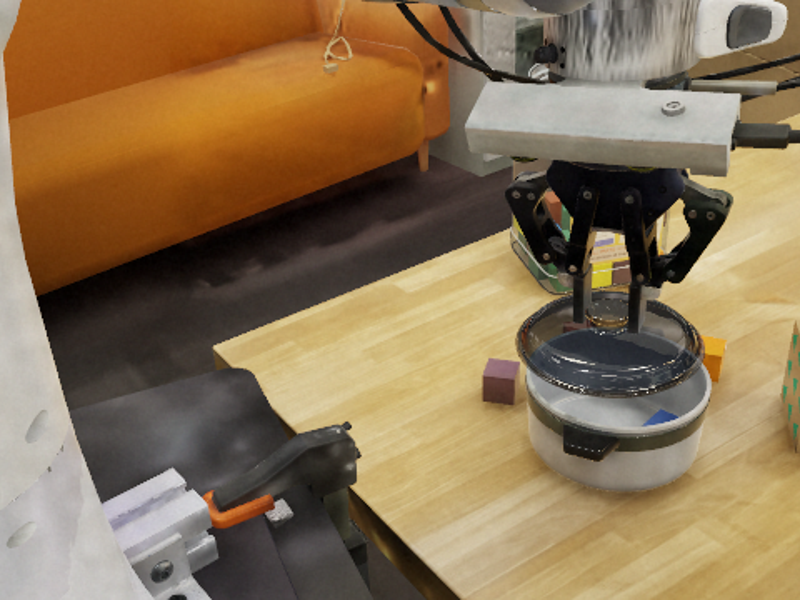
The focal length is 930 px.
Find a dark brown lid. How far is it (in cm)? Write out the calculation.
Pixel: (562, 344)
Opposite edges: (515, 344), (705, 344)
Size in pixels = 705 - 515 = 190 px
Physical size ≈ 12.5 cm
Distance from the camera = focal length × physical size / size in pixels = 930 × 12.5 / 190 = 61.2 cm
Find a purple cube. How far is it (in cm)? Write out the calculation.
Pixel: (499, 387)
Opposite edges: (500, 360), (500, 402)
Size in pixels = 402 - 360 = 42 px
Physical size ≈ 3.4 cm
Distance from the camera = focal length × physical size / size in pixels = 930 × 3.4 / 42 = 75.3 cm
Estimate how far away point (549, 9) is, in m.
0.433
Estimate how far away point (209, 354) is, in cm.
220.3
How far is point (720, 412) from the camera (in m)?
0.703
